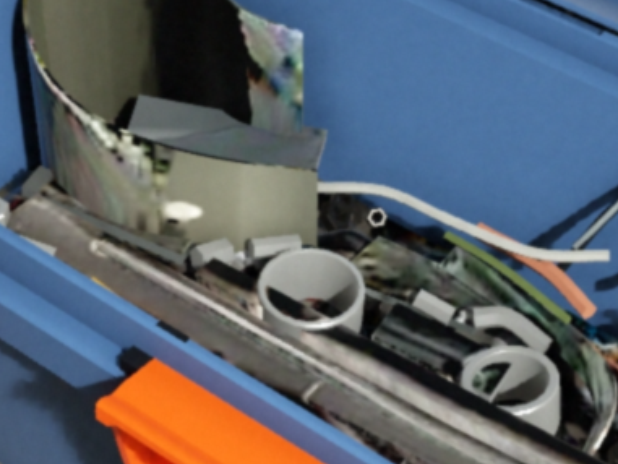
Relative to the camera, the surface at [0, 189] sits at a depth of 45.5 cm.
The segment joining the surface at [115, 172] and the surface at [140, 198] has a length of 1.0 cm.
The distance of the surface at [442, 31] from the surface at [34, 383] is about 14.5 cm.
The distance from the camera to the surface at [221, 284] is 40.3 cm.
